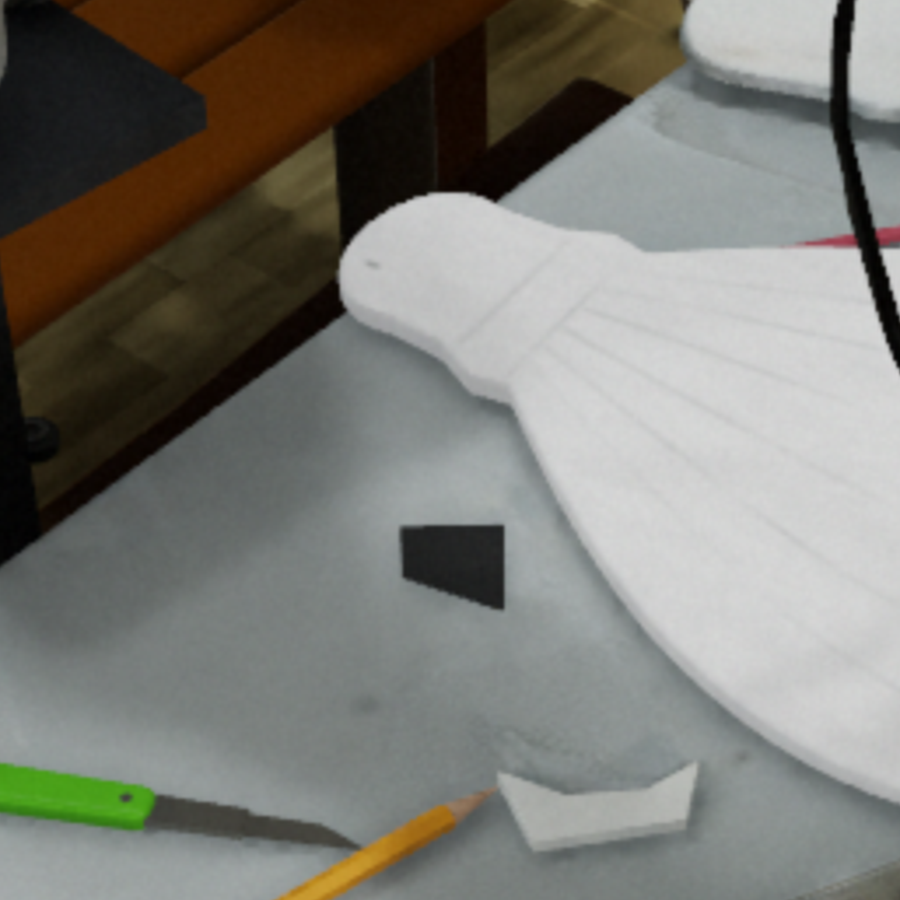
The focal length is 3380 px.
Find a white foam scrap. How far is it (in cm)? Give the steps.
Location: (611, 817)
Opposite edges: (511, 811), (689, 804)
Size in pixels = sqrt((689 - 511)^2 + (811 - 804)^2) = 178 px
Actual size: about 5.3 cm
Distance = focal length * actual size / size in pixels = 3380 * 5.3 / 178 = 100.6 cm
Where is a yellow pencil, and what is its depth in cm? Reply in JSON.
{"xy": [432, 828], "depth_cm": 100.0}
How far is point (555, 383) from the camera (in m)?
1.133
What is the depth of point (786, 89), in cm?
125.5
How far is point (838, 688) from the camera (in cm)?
104.0
